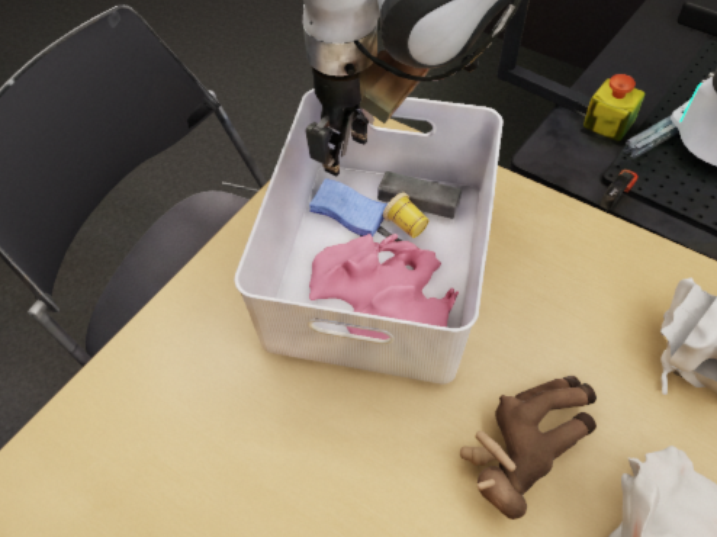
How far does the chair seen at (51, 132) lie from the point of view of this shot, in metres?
1.075 meters
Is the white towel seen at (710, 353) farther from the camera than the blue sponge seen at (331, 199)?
no
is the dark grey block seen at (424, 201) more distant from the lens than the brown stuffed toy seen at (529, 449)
yes
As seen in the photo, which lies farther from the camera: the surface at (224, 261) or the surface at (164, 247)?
the surface at (164, 247)
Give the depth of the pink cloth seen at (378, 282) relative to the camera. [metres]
1.009 meters
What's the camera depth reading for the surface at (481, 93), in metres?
2.752 meters
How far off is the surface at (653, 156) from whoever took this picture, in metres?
1.226 meters
